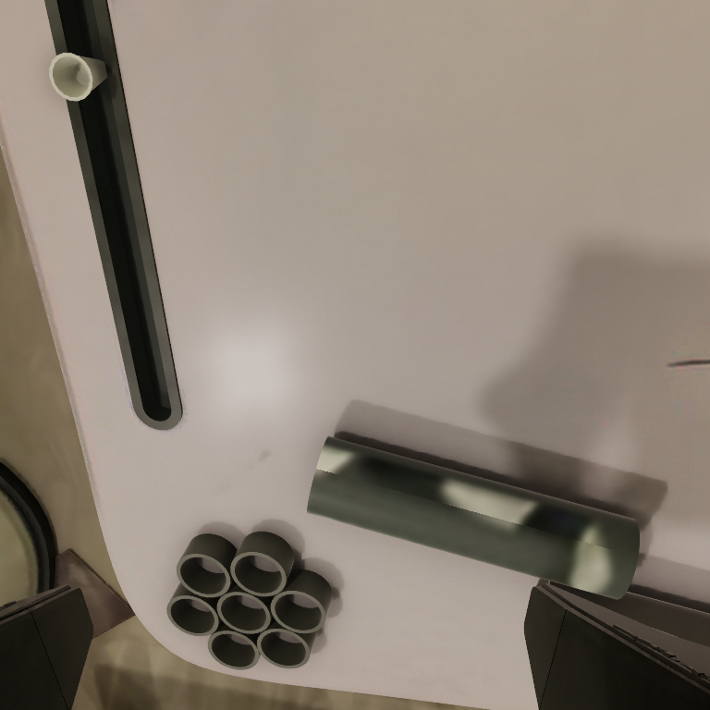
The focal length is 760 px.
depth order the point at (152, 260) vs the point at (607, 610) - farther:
The point at (152, 260)
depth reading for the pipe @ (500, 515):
287 mm
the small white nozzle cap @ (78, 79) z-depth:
268 mm
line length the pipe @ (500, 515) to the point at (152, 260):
166 mm
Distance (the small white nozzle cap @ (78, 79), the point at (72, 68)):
4 mm
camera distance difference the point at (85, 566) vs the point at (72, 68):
494 mm
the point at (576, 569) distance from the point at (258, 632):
157 mm
